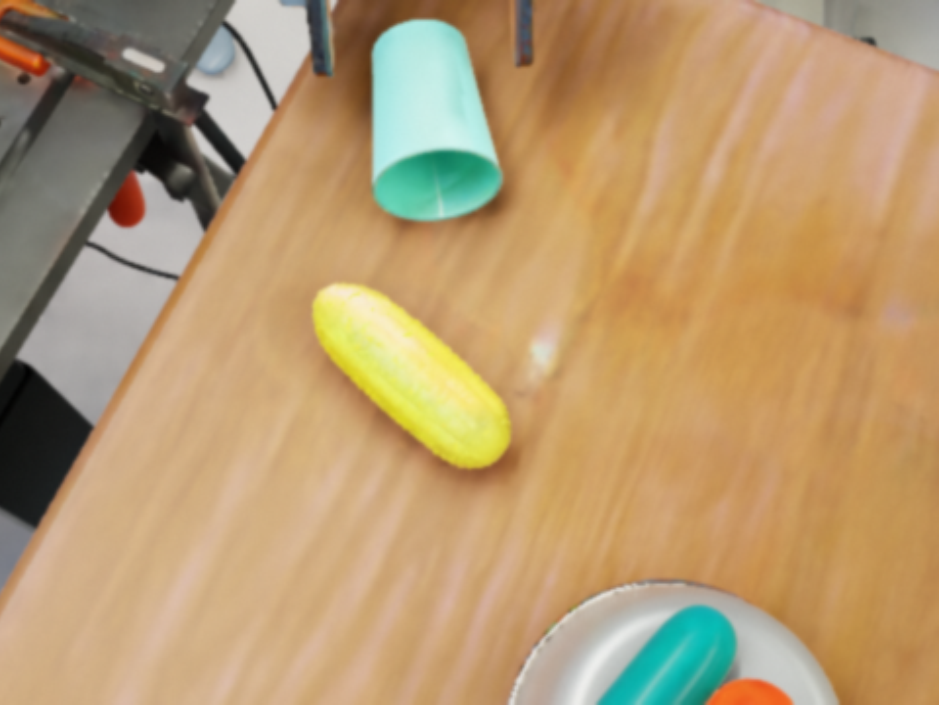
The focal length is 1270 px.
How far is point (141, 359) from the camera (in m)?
0.489
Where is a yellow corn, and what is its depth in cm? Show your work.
Location: (413, 361)
Edge pixels: (319, 292), (500, 454)
Apparent span = sqrt((500 - 319)^2 + (454 - 292)^2) = 243 px
Actual span ≈ 9.0 cm
Depth = focal length * actual span / apparent span = 1270 * 9.0 / 243 = 47.0 cm
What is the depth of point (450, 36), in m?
0.499
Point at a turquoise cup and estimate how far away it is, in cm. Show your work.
Location: (427, 145)
Edge pixels: (437, 22), (437, 221)
Apparent span = 221 - 22 = 199 px
Actual span ≈ 7.7 cm
Depth = focal length * actual span / apparent span = 1270 * 7.7 / 199 = 49.1 cm
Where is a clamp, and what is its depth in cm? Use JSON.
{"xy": [24, 46], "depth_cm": 56.3}
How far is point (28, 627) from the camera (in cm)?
45.3
